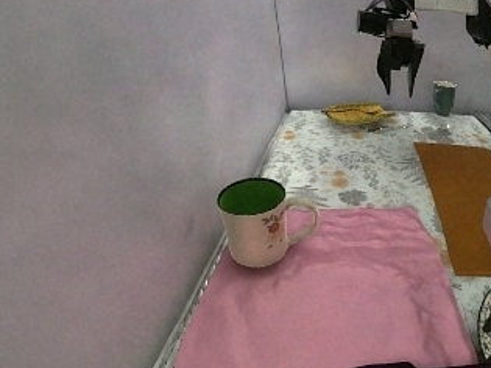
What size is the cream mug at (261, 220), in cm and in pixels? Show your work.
Physical span ≈ 13.7 cm
Endpoints: (226, 230), (314, 205)
Apparent span = √((314 − 226)² + (230 − 205)²) = 91 px
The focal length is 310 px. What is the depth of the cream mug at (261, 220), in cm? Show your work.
Depth = focal length × physical span ÷ apparent span = 310 × 13.7 ÷ 91 = 46.7 cm
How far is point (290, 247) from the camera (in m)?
0.505
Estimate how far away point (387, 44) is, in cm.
55.0
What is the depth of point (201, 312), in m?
0.418
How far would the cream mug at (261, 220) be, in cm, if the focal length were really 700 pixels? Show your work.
Depth = focal length × physical span ÷ apparent span = 700 × 13.7 ÷ 91 = 105.4 cm
